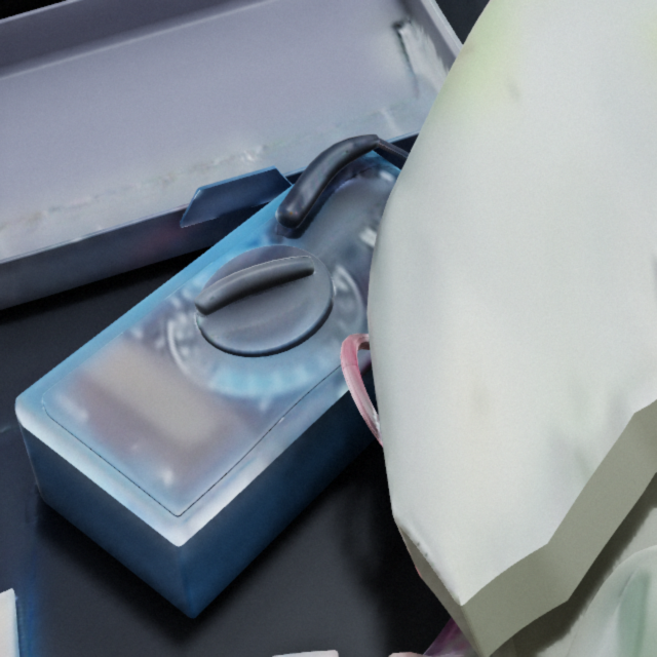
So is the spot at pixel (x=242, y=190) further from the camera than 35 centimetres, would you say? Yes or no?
Yes.
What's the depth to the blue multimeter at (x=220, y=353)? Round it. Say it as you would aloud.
Forty-seven centimetres.
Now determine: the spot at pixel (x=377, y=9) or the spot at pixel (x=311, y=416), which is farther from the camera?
The spot at pixel (x=377, y=9).
